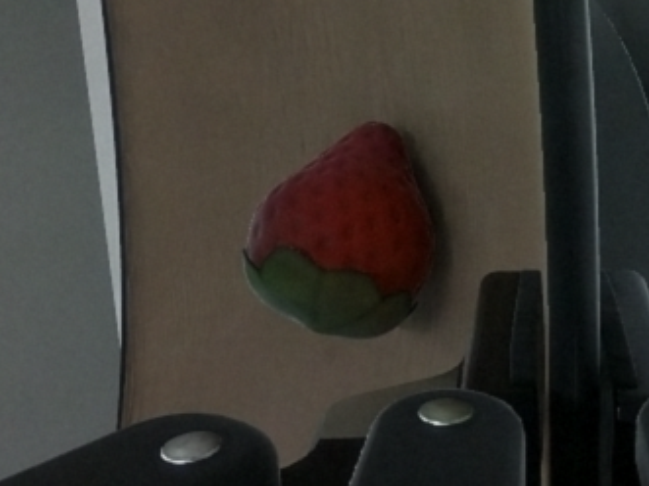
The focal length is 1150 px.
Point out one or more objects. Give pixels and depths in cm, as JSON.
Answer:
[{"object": "strawberry", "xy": [338, 263], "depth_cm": 19.1}]

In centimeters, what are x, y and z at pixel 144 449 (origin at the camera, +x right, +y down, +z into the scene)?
(-1.3, 1.5, 8.8)

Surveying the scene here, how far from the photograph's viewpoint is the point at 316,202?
0.193 meters

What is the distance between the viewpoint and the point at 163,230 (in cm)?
28.7

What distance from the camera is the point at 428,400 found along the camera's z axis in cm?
9.2

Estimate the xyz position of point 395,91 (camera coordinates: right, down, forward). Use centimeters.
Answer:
(1.3, -2.8, 21.2)

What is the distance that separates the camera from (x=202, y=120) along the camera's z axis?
0.886 ft

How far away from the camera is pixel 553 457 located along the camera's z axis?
0.098m

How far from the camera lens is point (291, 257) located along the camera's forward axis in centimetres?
19.1

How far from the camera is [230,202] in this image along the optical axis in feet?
0.887

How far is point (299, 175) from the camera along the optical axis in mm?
200
